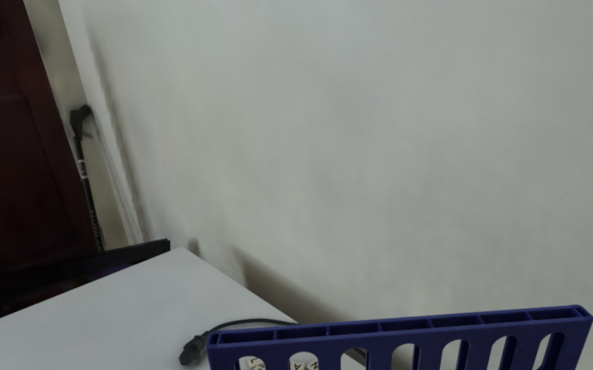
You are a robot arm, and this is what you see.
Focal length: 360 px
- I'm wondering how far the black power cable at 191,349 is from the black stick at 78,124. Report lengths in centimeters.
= 125.2
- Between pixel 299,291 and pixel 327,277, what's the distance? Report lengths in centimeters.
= 11.2
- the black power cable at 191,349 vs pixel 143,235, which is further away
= pixel 143,235
